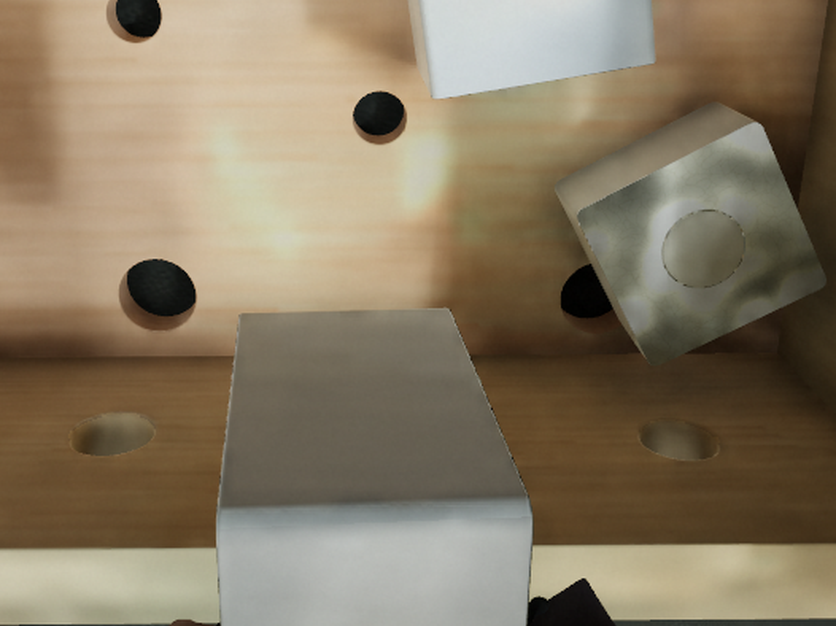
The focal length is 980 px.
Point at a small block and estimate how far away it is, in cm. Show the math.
Location: (738, 237)
Endpoints: (646, 135), (742, 325)
Span in the image = sqrt((742 - 646)^2 + (325 - 135)^2) = 213 px
Real span ≈ 4.2 cm
Distance = focal length * real span / span in the image = 980 * 4.2 / 213 = 19.3 cm
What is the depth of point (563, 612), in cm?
7.7
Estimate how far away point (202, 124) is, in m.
0.20
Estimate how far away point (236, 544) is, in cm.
6.5
